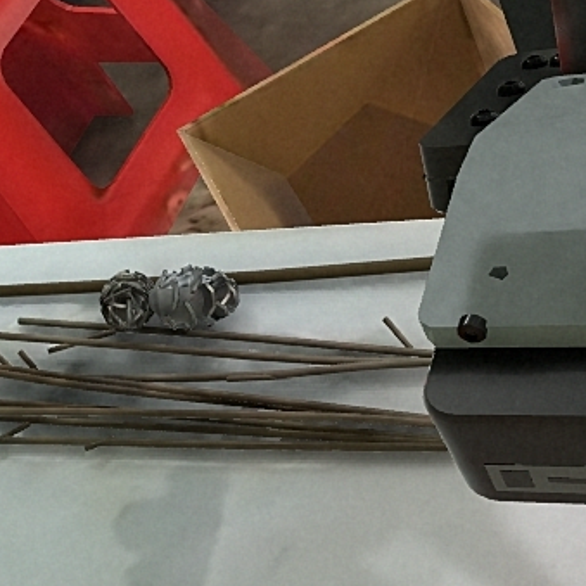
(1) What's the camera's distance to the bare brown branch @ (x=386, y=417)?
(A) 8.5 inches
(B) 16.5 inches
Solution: B
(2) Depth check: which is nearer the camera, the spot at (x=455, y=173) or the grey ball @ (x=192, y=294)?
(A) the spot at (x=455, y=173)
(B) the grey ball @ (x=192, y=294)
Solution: A
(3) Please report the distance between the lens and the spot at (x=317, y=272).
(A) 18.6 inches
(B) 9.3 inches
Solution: A
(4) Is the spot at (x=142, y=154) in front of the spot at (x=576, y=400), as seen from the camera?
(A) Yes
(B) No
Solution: B
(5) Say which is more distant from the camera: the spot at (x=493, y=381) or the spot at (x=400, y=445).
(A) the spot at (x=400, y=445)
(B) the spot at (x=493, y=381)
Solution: A
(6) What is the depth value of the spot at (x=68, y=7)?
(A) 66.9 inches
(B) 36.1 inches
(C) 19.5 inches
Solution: A
